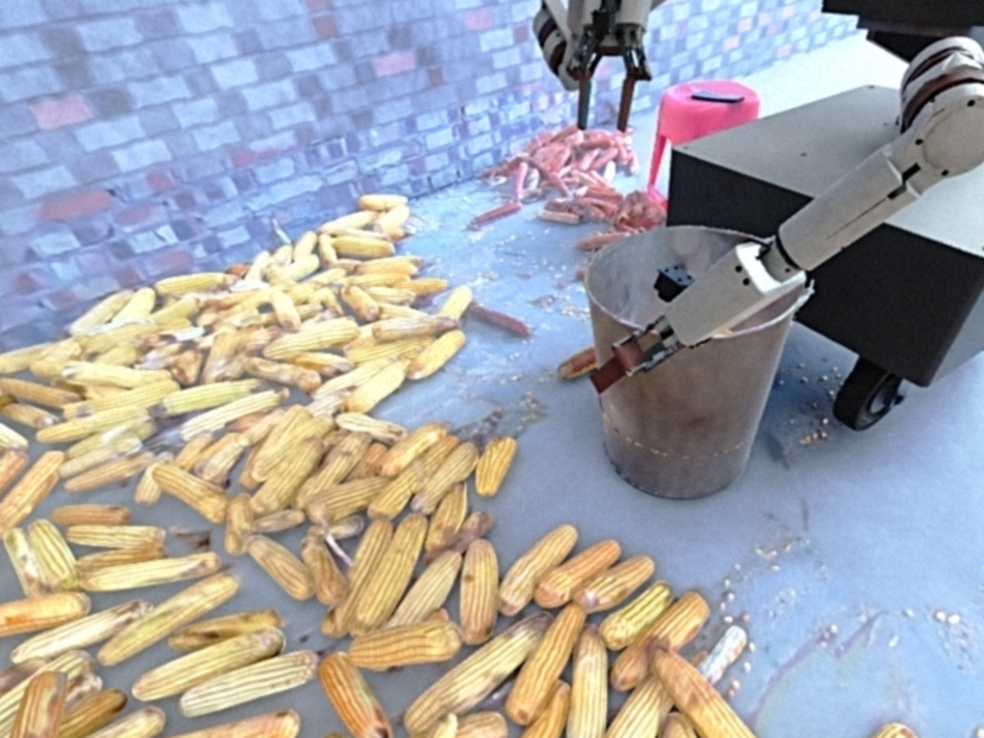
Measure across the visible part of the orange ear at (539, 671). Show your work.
Actual size ≈ 16.5 cm
Edge pixels: (510, 719), (579, 608)
Size in pixels = √((579 − 510)² + (719 − 608)²) = 131 px
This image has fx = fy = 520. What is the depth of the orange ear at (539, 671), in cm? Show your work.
Depth = focal length × actual size ÷ size in pixels = 520 × 16.5 ÷ 131 = 65.5 cm
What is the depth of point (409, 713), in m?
0.637
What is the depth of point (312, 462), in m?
0.926
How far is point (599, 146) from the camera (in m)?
1.963
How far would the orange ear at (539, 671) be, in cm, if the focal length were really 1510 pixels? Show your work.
Depth = focal length × actual size ÷ size in pixels = 1510 × 16.5 ÷ 131 = 190.2 cm
